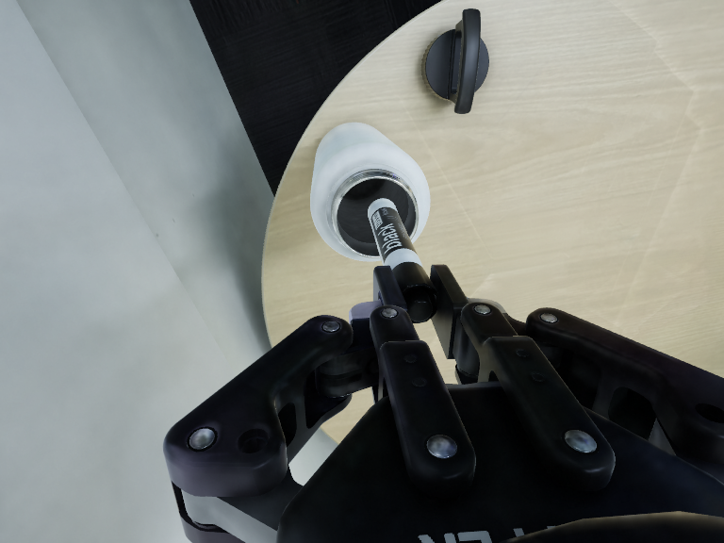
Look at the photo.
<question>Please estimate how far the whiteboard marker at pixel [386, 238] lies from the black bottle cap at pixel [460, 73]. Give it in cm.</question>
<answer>That's roughly 28.1cm.</answer>
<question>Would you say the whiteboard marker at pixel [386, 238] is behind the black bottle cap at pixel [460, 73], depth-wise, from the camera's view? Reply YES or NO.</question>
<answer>NO</answer>
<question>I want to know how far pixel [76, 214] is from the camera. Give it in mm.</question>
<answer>It's roughly 287mm from the lens.</answer>
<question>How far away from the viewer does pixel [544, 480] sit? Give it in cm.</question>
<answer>Pixel [544, 480] sits about 7.7cm away.</answer>
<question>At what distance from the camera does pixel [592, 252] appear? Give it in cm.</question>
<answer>The camera is 56.6cm from pixel [592, 252].</answer>
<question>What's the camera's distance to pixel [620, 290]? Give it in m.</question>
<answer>0.593m from the camera.</answer>
